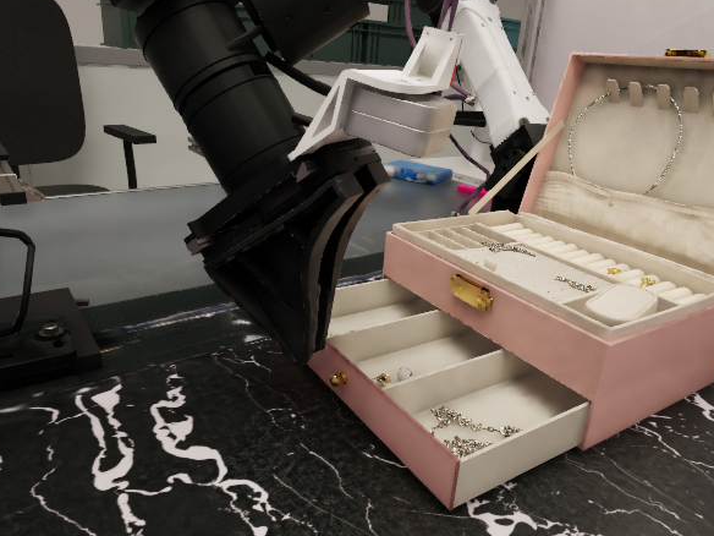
The necklace at (443, 415) is how far from the camera? -> 35.5 centimetres
Distance of the pink jewelry box at (693, 258) from the lens? -> 44.3 centimetres
Is the point at (174, 357) nearer to the point the photo was taken from than the point at (440, 56)? Answer yes or no. -> no
distance camera the point at (234, 76) -> 28.4 centimetres
Is the point at (692, 274) farther from the camera than the point at (169, 524), or is it the other way around? -> the point at (692, 274)
What's the distance from my viewpoint to the point at (483, 227)? -> 52.8 centimetres
Give the 3D distance separating the point at (692, 274) and the point at (483, 227). -> 18.1 centimetres
Please verify whether the lens is less than 90 centimetres from the point at (613, 142). Answer yes or no. -> yes
